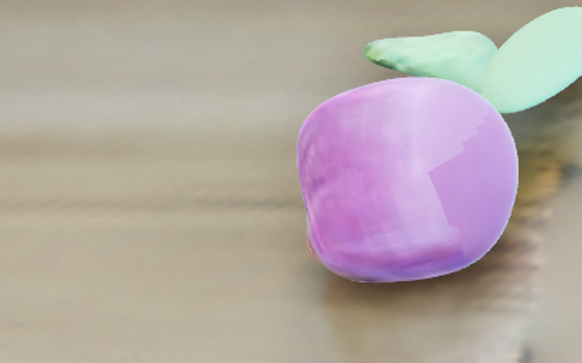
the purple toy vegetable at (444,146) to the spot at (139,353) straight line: 9.2 cm.
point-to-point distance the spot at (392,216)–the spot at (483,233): 2.5 cm.
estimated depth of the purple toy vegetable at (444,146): 77.6 cm.
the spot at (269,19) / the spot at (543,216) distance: 10.8 cm.
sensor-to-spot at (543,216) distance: 81.4 cm.
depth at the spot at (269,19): 88.0 cm.
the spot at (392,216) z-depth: 77.6 cm.
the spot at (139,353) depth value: 80.2 cm.
